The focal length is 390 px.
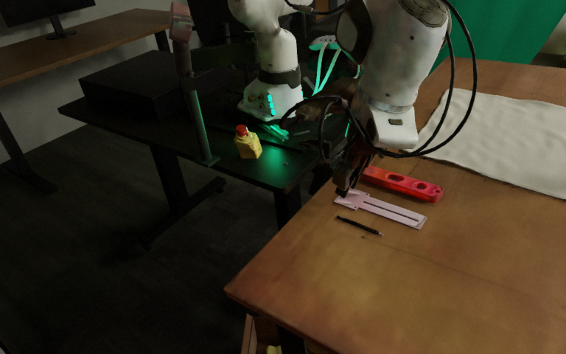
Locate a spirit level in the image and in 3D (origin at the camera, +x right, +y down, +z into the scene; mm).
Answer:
(404, 182), at (245, 11, 794)

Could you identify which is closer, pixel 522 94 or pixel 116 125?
pixel 522 94

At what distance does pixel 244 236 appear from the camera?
6.462ft

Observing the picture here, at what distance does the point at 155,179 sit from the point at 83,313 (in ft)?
3.202

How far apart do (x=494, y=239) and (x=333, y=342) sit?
0.340m

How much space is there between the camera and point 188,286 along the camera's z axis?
174.0 cm

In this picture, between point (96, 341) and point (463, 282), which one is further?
point (96, 341)

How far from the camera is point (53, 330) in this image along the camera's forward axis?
161.9 cm

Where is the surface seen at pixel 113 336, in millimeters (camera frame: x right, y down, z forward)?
(-673, 635, 1565)

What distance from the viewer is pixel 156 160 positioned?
1.813 metres

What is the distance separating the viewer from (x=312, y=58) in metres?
1.347

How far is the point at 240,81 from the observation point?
1.604m

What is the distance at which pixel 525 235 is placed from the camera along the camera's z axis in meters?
0.671

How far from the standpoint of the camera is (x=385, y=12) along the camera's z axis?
517 mm

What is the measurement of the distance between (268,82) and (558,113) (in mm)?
762

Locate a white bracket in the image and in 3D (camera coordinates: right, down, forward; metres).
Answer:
(364, 204), at (0.160, 0.054, 0.771)

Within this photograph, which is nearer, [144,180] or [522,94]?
[522,94]

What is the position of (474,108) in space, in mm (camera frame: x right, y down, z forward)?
(511, -182, 1052)

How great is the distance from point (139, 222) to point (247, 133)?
1.313m
